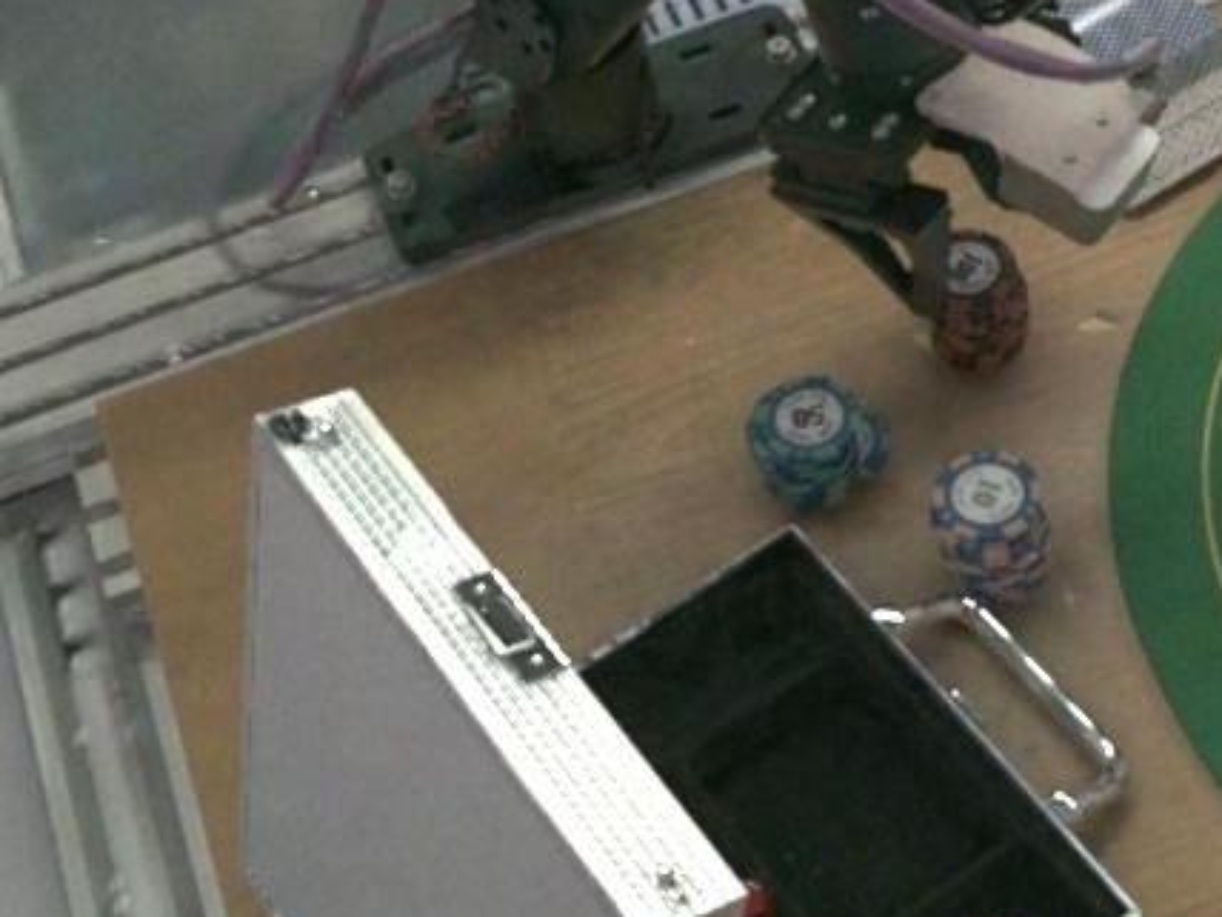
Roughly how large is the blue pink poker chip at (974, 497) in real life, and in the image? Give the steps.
True span ≈ 3.9 cm
Edges: (934, 497), (1042, 497)
Span in pixels = 1042 − 934 = 108 px
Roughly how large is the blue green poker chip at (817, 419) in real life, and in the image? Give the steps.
True span ≈ 4.0 cm
Edges: (757, 419), (861, 419)
Span in pixels = 861 − 757 = 104 px
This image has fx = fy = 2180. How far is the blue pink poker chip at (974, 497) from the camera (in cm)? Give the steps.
Depth = focal length × true span ÷ span in pixels = 2180 × 3.9 ÷ 108 = 78.7 cm
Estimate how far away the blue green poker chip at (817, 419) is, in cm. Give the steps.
Depth = focal length × true span ÷ span in pixels = 2180 × 4.0 ÷ 104 = 83.8 cm
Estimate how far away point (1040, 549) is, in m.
0.798
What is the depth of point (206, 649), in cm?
85.3
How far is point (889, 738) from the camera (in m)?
0.789
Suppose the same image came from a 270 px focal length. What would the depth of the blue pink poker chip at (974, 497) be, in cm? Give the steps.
Depth = focal length × true span ÷ span in pixels = 270 × 3.9 ÷ 108 = 9.8 cm
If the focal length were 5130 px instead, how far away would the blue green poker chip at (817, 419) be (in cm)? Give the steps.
Depth = focal length × true span ÷ span in pixels = 5130 × 4.0 ÷ 104 = 197.3 cm
